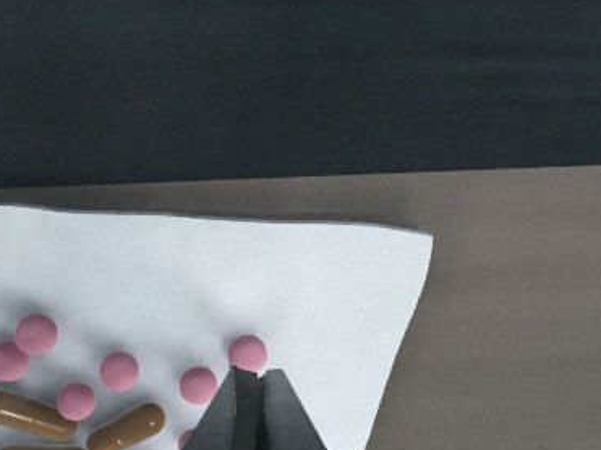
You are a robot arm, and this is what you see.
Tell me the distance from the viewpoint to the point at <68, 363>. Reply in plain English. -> Approximately 17.6 cm.
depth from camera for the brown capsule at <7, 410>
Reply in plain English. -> Approximately 17.7 cm.
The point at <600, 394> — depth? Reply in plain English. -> 20.5 cm from the camera.
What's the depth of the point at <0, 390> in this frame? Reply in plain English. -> The camera is 17.9 cm from the point at <0, 390>.
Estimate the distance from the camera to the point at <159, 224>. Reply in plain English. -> It's about 15.1 cm away.
